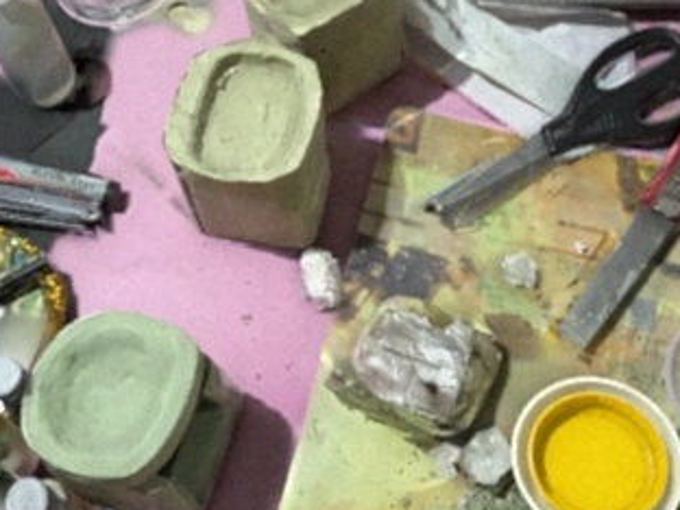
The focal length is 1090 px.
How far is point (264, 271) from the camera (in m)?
0.645
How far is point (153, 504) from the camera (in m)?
0.537
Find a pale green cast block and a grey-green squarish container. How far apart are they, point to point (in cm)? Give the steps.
Pale green cast block: at (219, 144), depth ≈ 60.0 cm
Grey-green squarish container: at (112, 395), depth ≈ 54.9 cm
Difference in the image plane ≈ 13.7 cm
Depth difference = 60.0 - 54.9 = 5.1 cm
Total distance = sqrt(difference in the image plane^2 + depth difference^2) = sqrt(13.7^2 + 5.1^2) = 14.6 cm
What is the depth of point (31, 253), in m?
0.654
